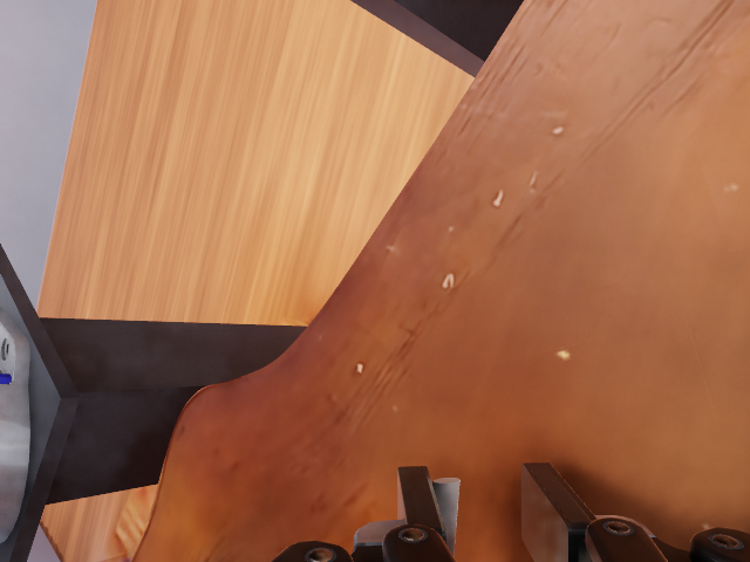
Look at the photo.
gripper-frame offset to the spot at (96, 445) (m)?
left: 0.251, down: 0.099, forward: 0.327
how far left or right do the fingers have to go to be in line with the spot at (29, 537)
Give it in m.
left: 0.265
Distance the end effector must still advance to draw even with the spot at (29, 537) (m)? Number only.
0.249
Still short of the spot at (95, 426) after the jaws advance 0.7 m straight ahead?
No.
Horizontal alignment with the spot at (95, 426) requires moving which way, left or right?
left
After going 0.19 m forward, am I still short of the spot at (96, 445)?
Yes.
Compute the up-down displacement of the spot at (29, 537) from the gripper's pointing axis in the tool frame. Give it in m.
down: 0.138
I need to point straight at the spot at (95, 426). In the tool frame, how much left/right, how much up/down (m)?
left: 0.248, down: 0.080
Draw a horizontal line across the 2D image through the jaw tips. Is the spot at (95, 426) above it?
Yes.
